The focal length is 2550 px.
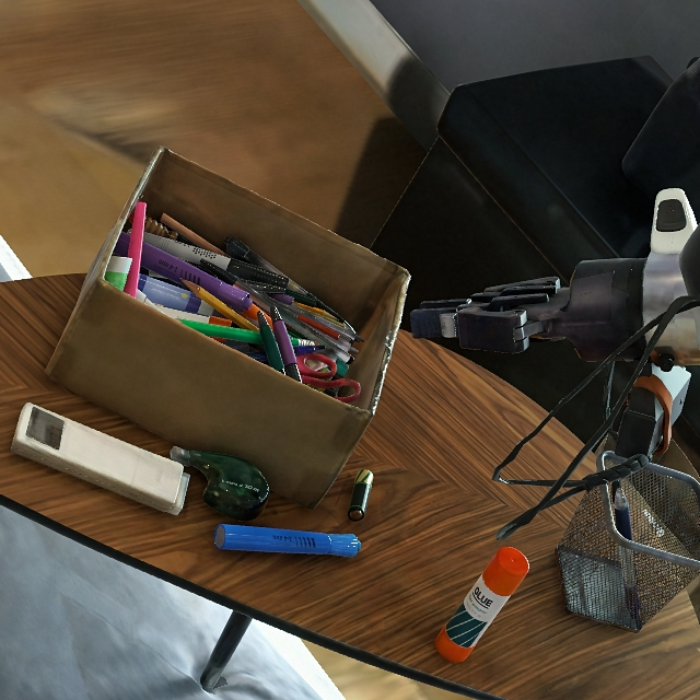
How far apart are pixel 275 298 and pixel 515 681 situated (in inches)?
14.61

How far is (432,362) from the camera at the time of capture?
218.5 cm

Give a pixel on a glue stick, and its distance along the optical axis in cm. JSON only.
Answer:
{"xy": [455, 633], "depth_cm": 191.2}

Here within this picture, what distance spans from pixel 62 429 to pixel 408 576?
0.966 feet

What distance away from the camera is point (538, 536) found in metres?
2.080

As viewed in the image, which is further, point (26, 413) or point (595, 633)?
point (595, 633)

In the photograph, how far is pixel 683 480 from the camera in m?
2.046

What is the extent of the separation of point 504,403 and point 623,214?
53.18 inches

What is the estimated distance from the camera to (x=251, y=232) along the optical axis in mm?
2080

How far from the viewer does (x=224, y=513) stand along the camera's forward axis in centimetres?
192.5

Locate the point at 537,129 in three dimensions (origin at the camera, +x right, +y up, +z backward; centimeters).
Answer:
(26.1, 30.7, -355.2)

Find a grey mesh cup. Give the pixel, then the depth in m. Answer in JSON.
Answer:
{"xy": [597, 593], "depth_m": 2.057}

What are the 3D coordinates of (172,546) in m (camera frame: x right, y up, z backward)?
(-0.131, -0.145, -1.882)

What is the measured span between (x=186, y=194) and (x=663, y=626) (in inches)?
20.53

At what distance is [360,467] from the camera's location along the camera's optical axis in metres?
2.042

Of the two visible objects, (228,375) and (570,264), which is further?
(570,264)

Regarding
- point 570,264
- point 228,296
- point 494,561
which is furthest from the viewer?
point 570,264

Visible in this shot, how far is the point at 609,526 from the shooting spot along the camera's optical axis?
1958 millimetres

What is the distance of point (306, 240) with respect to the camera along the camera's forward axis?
81.59 inches
